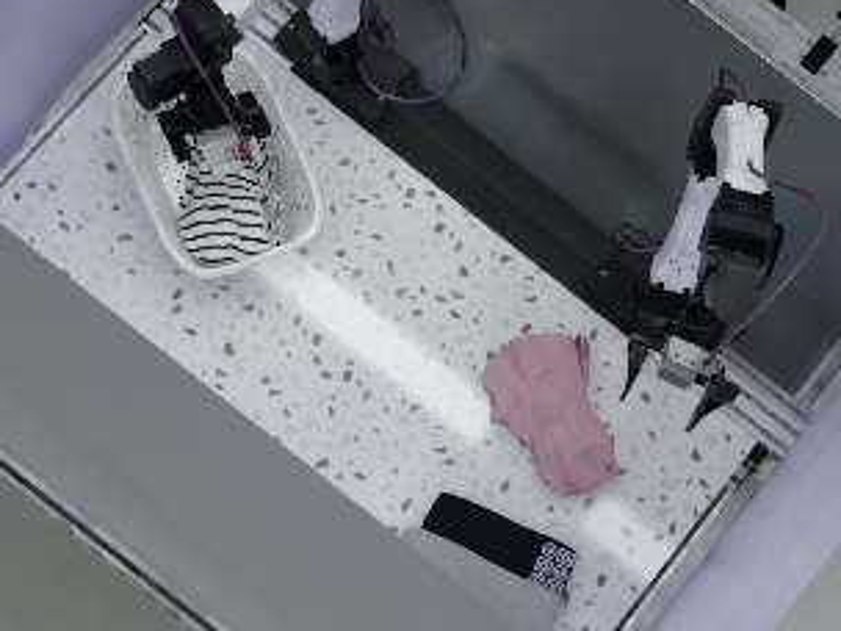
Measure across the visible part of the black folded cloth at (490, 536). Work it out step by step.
Real span ≈ 22.0 cm
Endpoints: (431, 509), (569, 572)
Apparent span = √((569 - 431)² + (572 - 509)²) = 152 px
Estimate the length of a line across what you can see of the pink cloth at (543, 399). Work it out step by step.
Real span ≈ 24.2 cm
Endpoints: (527, 335), (568, 494)
Apparent span = √((568 - 527)² + (494 - 335)²) = 164 px
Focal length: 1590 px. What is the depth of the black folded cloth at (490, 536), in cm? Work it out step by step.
Depth = focal length · real span / apparent span = 1590 · 22.0 / 152 = 230.1 cm
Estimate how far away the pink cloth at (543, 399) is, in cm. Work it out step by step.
Depth = focal length · real span / apparent span = 1590 · 24.2 / 164 = 234.6 cm
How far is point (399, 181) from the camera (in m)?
2.431
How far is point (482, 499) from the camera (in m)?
2.339
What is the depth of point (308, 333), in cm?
236.2
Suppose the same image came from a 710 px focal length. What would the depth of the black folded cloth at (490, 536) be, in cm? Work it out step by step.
Depth = focal length · real span / apparent span = 710 · 22.0 / 152 = 102.8 cm
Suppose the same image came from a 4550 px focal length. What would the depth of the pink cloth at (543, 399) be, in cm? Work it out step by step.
Depth = focal length · real span / apparent span = 4550 · 24.2 / 164 = 671.4 cm
